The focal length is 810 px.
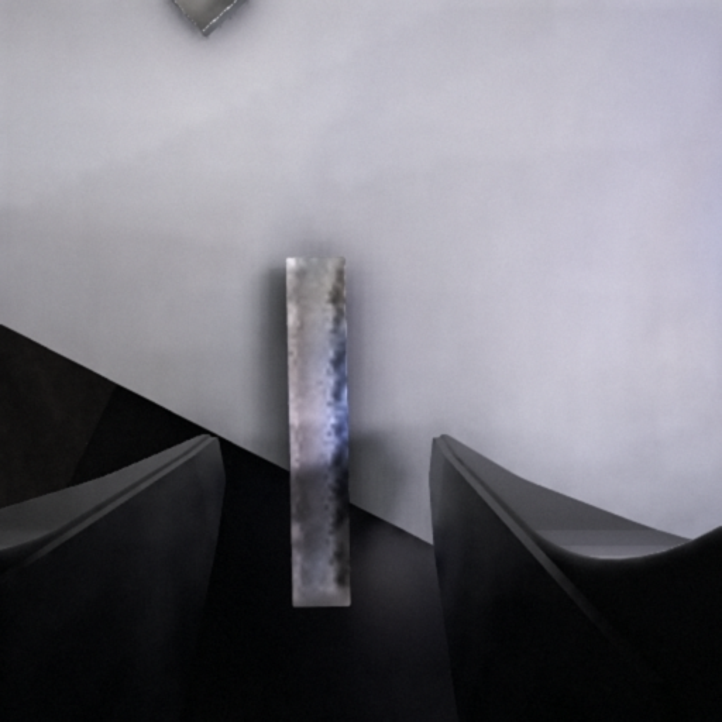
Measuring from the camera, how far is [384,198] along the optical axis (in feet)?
0.486

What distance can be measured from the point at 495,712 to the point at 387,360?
7.6 cm

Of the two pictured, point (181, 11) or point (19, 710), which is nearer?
point (19, 710)

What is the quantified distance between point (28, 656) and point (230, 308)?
93 millimetres

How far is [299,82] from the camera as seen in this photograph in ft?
0.487

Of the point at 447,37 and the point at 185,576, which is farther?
the point at 447,37

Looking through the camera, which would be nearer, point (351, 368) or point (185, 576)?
point (185, 576)

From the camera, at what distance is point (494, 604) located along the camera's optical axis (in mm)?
80

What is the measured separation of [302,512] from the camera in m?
0.133

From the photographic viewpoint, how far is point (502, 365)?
0.148 meters

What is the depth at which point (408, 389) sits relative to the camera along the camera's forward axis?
148 millimetres

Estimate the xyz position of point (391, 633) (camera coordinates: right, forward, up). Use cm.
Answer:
(0.6, 15.4, -5.2)

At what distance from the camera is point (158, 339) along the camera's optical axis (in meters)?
0.149

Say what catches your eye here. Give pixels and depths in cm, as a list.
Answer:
- grey metal block [327, 344]: 13.3 cm

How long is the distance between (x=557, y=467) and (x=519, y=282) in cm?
3.5

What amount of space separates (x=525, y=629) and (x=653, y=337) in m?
0.093

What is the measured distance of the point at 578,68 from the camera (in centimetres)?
14.8

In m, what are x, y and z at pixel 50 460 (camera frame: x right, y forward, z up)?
(-0.351, 0.911, -0.112)
